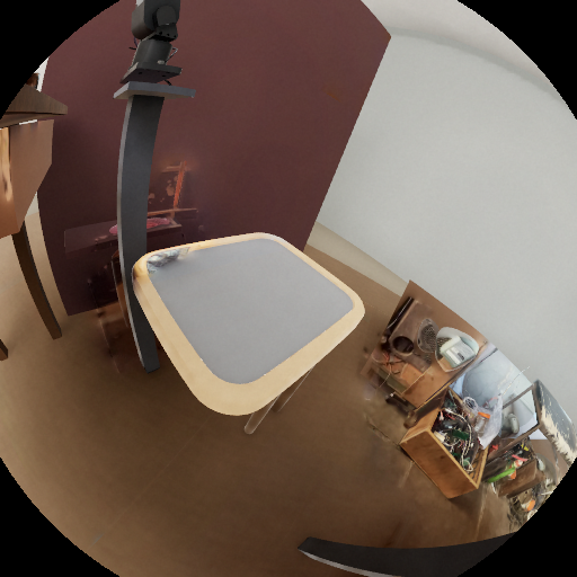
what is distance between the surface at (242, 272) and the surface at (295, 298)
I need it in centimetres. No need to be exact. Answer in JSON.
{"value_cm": 11}
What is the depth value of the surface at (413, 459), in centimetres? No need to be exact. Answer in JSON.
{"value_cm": 65}
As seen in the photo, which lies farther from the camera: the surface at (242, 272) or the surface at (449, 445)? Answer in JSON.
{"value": "surface at (449, 445)"}
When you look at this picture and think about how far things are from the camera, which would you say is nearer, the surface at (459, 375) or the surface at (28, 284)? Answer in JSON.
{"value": "surface at (28, 284)"}
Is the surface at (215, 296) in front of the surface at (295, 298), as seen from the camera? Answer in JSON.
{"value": true}
